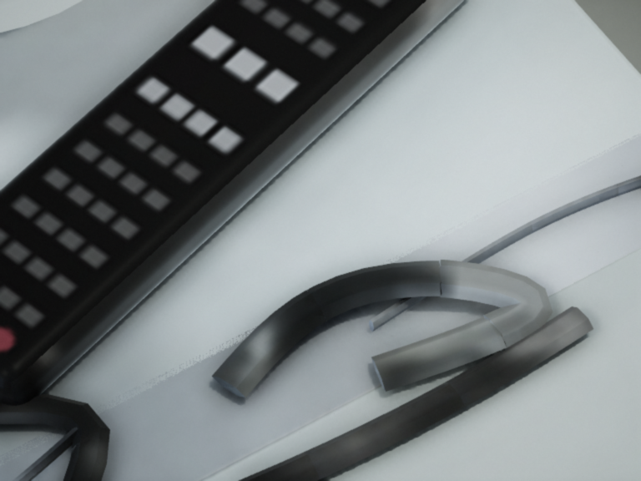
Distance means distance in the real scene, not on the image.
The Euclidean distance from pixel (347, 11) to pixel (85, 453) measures thirteen centimetres.
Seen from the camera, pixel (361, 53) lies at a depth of sixty-one centimetres.
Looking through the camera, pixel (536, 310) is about fifty-eight centimetres away.
